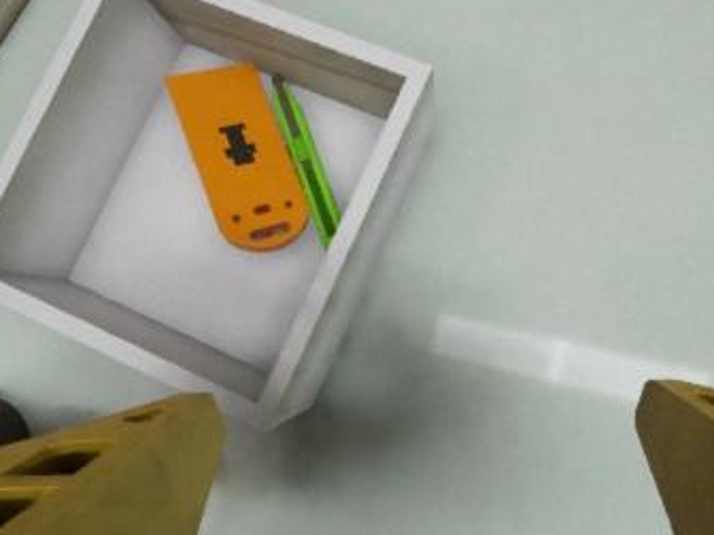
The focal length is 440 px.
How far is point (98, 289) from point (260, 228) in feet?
0.335

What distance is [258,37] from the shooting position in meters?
0.218

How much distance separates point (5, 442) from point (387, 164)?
0.242 meters

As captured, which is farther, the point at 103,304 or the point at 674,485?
the point at 103,304

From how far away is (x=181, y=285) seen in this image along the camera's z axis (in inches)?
9.82

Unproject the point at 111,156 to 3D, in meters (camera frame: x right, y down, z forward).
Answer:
(-0.126, -0.058, 0.257)

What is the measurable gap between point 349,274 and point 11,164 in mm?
155

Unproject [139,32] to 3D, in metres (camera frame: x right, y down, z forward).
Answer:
(-0.105, -0.117, 0.243)

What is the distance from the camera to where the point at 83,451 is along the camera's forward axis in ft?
0.264

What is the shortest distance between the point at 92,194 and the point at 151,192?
1.09 inches

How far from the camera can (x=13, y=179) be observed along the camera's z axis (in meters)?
0.218

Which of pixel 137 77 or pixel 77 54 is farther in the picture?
pixel 137 77

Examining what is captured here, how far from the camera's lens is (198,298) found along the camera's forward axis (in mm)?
246

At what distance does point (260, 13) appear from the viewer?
20.3 cm

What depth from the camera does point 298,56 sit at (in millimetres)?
216

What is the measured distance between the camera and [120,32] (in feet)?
0.768

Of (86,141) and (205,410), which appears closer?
(205,410)
